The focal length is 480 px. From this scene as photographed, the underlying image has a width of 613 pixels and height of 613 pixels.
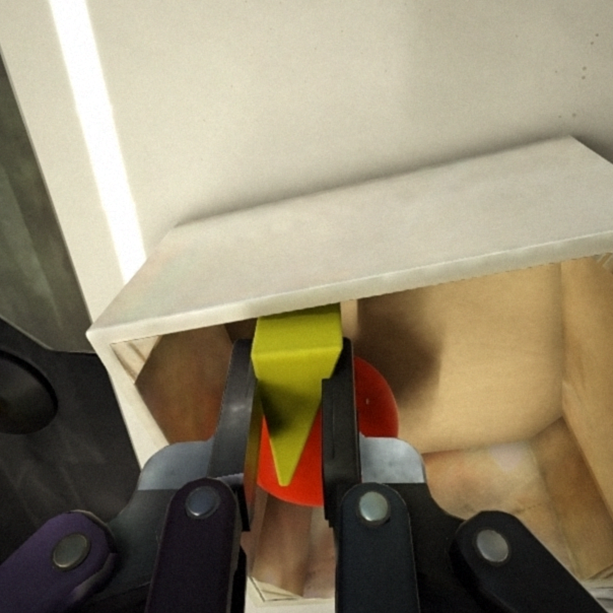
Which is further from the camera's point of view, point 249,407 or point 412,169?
point 412,169

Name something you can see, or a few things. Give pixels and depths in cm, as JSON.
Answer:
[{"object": "toy cheese wedge", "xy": [304, 340], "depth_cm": 10.4}]

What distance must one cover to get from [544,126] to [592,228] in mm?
62

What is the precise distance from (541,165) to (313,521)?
0.161 meters

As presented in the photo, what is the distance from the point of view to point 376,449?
0.095 meters

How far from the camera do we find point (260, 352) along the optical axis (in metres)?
0.102

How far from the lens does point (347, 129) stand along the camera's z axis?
14.6 cm

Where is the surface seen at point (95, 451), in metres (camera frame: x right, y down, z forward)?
(-0.689, 0.472, 1.623)

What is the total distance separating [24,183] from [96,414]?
74.3cm

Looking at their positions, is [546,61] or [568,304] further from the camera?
[568,304]

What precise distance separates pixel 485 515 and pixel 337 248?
0.216ft

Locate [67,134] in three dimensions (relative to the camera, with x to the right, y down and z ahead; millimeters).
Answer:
(-78, -56, 156)

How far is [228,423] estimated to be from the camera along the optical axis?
0.097m

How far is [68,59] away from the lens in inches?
5.63

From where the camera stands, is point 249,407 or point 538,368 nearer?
point 249,407

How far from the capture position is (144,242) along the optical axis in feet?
0.577

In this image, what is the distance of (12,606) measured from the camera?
72mm

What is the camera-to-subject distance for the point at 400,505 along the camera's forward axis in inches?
3.22
